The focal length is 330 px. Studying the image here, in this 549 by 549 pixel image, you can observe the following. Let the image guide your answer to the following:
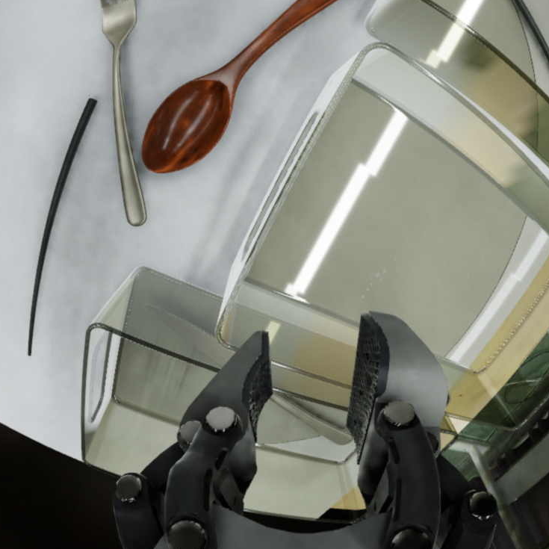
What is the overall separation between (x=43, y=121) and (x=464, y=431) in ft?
5.543

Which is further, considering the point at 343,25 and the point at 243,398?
the point at 343,25

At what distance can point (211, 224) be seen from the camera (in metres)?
0.215

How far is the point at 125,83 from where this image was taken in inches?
6.83

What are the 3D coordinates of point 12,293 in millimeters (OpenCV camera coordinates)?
(-230, 12, 231)

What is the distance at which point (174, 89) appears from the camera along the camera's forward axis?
6.98 inches

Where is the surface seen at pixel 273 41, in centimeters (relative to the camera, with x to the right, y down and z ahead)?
(-0.4, -13.0, 15.7)

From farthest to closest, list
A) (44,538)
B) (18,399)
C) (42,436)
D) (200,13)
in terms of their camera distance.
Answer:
(44,538) > (42,436) > (18,399) > (200,13)

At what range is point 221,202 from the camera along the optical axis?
8.21 inches

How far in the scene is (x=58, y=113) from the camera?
177 mm

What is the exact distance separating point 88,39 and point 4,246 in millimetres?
168

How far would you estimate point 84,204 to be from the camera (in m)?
0.205

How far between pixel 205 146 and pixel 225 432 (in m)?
0.159

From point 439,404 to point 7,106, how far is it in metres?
0.303

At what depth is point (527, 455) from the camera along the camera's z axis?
954mm

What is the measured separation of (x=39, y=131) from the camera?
7.11 inches

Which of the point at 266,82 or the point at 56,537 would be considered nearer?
the point at 266,82
